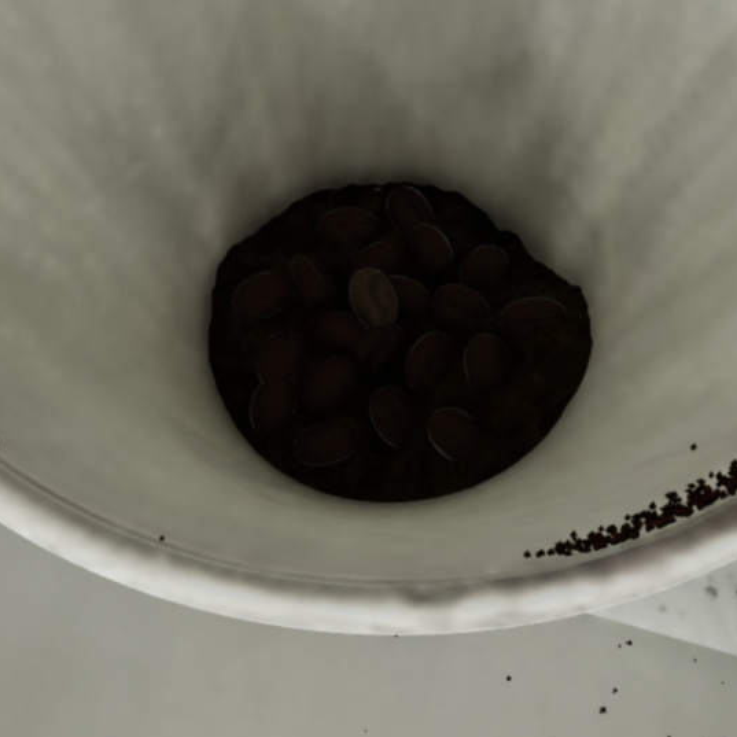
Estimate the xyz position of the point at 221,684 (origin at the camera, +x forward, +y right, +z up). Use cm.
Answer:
(15.8, -2.7, -5.7)

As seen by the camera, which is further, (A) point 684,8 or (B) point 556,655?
(B) point 556,655

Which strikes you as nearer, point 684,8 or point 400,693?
point 684,8

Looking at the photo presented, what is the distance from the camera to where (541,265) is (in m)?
0.16

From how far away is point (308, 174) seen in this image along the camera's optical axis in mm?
159

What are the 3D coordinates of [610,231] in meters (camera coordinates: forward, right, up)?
(0.130, 0.035, 0.020)

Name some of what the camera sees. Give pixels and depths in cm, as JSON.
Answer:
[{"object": "coffee bean", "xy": [373, 291], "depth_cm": 15.0}]

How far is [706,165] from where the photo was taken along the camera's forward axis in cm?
10.3

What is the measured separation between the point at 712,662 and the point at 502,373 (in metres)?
0.07

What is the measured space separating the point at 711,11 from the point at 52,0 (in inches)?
2.70

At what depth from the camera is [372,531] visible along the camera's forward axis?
0.280ft

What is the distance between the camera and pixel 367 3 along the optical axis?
12.3 centimetres

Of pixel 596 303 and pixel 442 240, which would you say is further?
pixel 442 240

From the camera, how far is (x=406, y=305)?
0.15 m

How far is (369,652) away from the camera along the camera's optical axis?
0.16 m

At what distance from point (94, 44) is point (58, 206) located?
0.74 inches

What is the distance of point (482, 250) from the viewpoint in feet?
0.52

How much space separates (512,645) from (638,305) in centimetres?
7.2
